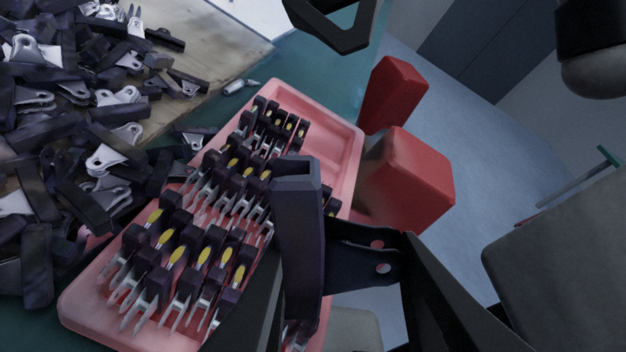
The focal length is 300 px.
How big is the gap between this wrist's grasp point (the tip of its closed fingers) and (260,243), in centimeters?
27.1

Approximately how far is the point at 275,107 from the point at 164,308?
29.6 cm

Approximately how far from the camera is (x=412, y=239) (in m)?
0.095

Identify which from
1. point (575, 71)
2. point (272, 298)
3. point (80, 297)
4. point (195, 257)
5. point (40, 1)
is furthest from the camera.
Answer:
point (40, 1)

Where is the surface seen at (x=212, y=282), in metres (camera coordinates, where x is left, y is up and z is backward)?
(0.082, -0.086, -0.245)

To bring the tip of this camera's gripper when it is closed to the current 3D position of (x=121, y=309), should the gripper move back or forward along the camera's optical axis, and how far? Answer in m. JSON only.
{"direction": "forward", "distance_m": 0.114}

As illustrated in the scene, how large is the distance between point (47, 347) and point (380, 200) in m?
1.053

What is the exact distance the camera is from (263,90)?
0.528 metres

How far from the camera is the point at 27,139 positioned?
266mm

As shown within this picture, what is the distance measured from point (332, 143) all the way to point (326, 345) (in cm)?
60.4

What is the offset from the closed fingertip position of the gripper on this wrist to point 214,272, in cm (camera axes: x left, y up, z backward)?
(9.1, -5.7, -14.2)

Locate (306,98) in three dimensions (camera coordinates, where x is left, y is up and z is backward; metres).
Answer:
(0.012, 0.151, -0.585)

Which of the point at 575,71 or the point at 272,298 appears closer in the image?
the point at 272,298

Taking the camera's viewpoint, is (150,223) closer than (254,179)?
Yes

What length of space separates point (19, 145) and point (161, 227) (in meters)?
0.142

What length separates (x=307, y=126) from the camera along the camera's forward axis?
0.451 metres

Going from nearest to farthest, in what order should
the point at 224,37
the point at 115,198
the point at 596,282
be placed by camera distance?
the point at 115,198 < the point at 596,282 < the point at 224,37

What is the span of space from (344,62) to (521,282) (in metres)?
0.742

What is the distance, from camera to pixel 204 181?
333 mm

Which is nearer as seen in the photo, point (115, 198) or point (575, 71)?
point (115, 198)

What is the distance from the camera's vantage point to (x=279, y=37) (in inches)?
30.59

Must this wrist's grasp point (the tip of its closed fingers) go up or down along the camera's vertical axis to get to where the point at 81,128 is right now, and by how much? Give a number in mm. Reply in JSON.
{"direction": "up", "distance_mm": 70}

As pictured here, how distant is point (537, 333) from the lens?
336 millimetres

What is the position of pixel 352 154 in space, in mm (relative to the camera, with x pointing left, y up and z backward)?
(-69, 37, -530)

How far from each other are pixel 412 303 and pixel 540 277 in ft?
1.163

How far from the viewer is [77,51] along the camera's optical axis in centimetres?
37.7

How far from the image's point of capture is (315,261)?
3.55 inches
